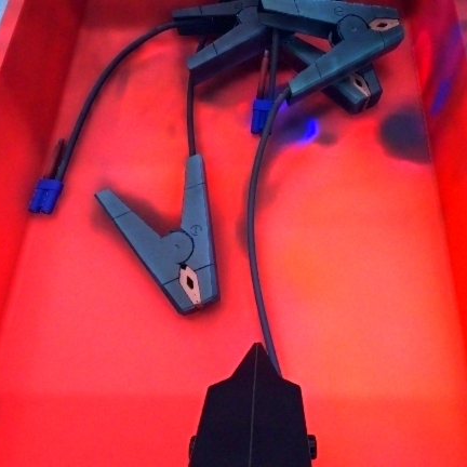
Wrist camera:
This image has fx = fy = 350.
### How far would my fingertips travel in a straight line to get to the black clamp at pixel [371, 41]? A rough figure will do.
About 27 cm straight-line.

### Up or down from the gripper's aim in the wrist cam: how far to the surface at [89, 38]? A rough figure will do.
Target offset 18 cm up.

### What would it take, sideways and vertically, for the arm to point at the surface at [77, 438]? A rough figure will do.
Move 12 cm left and 11 cm down to align with the surface at [77, 438].

### What's the distance to the surface at [89, 38] from the camera position? A rough figure will do.
Somewhere near 35 cm.

### Range to the surface at [77, 438]? A rough figure will do.
Estimated at 23 cm.

### How much left-right adjustment before the fingers are lined up with the surface at [89, 38]? A rough figure will do.
17 cm left.

